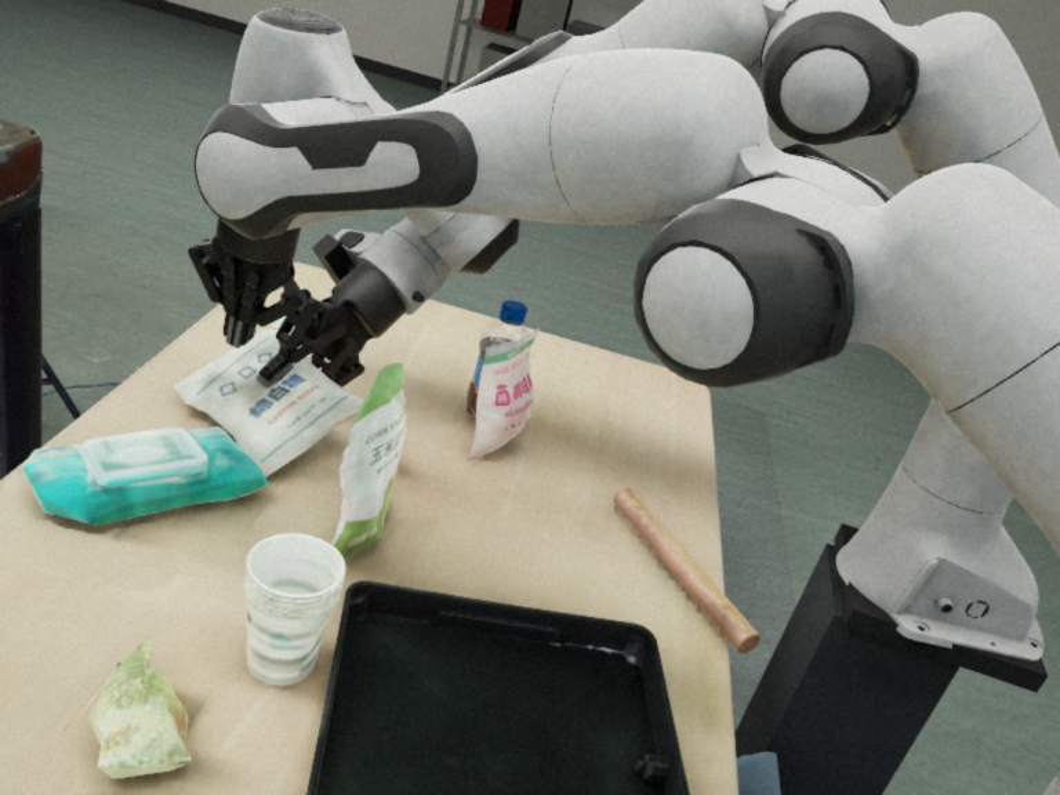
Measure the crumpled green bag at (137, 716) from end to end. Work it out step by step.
Real size ≈ 8.1 cm
Endpoints: (126, 658), (148, 774)
Size in pixels = √((148 − 126)² + (774 − 658)²) = 118 px
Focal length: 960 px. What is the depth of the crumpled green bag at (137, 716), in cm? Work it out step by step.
Distance = focal length × real size / size in pixels = 960 × 8.1 / 118 = 65.9 cm
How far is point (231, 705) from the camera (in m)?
0.718
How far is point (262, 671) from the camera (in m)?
0.739
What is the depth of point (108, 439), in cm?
88.1
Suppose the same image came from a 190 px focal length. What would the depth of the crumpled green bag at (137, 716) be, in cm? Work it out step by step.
Distance = focal length × real size / size in pixels = 190 × 8.1 / 118 = 13.0 cm
